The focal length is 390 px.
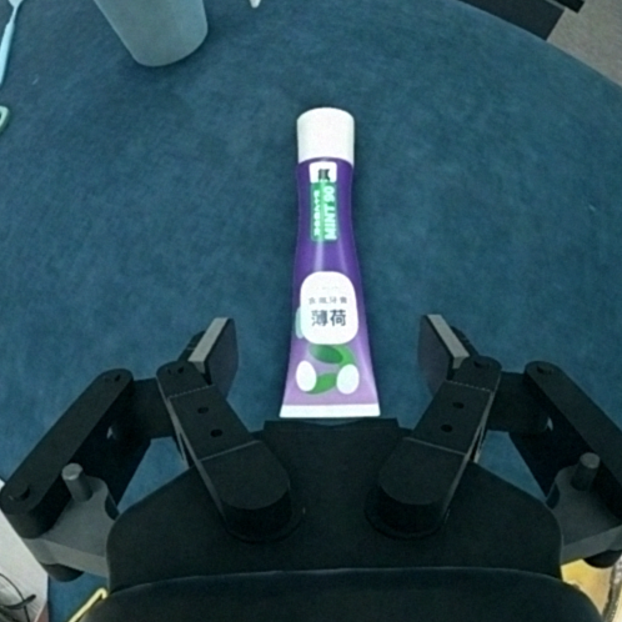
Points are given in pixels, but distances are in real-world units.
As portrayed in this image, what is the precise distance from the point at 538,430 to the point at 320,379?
0.115 m

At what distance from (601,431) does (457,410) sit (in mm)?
37

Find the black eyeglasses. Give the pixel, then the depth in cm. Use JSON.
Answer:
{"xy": [4, 588], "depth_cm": 18.5}

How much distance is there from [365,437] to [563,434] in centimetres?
4.9

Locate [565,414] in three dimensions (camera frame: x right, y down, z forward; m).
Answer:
(0.061, 0.026, 0.079)

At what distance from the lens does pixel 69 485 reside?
2.62 inches

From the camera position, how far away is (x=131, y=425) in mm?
104

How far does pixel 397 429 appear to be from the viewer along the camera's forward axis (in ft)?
0.276

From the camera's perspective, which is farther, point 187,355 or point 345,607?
point 187,355

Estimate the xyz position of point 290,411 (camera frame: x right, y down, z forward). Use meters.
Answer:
(-0.011, 0.054, 0.206)

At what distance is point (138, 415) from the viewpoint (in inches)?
4.07

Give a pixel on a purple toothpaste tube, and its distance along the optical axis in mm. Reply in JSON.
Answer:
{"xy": [322, 297], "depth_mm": 195}

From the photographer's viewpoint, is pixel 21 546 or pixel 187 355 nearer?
pixel 187 355

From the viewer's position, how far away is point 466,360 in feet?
0.355

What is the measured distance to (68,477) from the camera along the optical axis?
0.066m

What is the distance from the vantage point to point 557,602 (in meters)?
0.024

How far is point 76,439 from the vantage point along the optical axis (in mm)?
77

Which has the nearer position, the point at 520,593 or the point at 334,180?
the point at 520,593

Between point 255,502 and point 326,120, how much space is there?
19.4 cm
